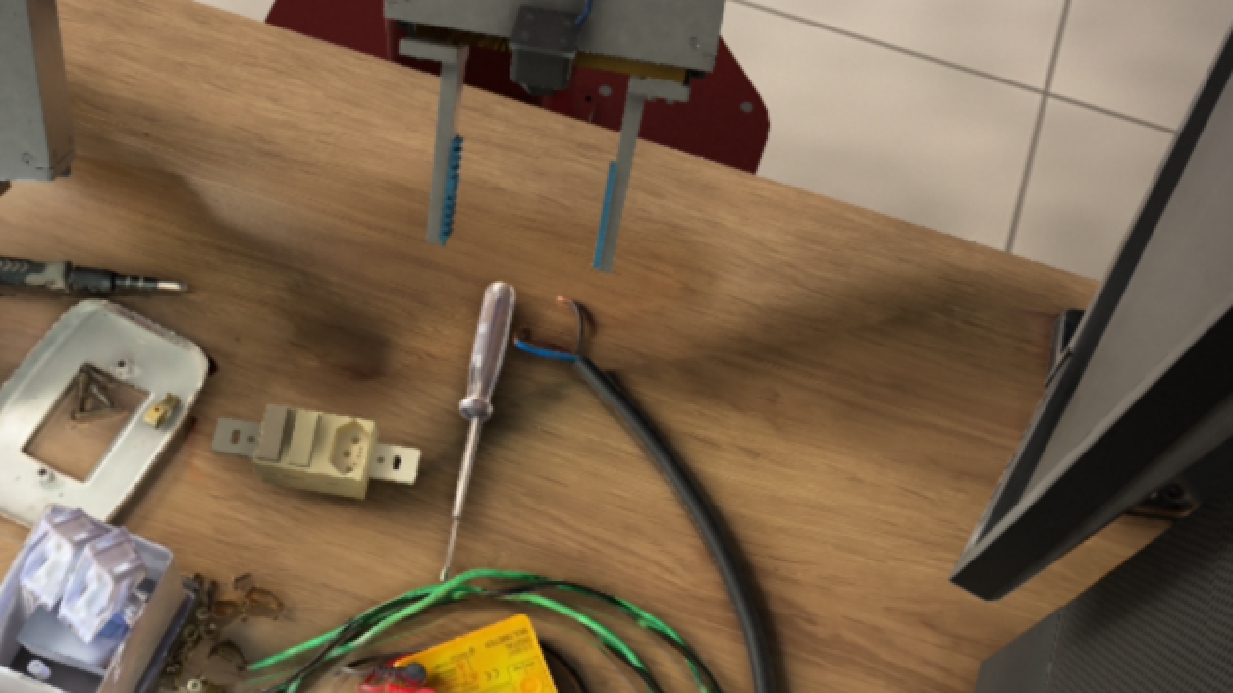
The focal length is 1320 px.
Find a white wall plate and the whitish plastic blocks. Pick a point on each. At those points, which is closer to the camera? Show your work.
White wall plate: at (97, 336), depth: about 70.8 cm
Whitish plastic blocks: at (61, 550), depth: about 59.8 cm
Depths: 59.8 < 70.8
Answer: whitish plastic blocks
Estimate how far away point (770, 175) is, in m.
1.676
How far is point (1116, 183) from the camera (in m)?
1.703
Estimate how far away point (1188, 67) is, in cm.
178.0
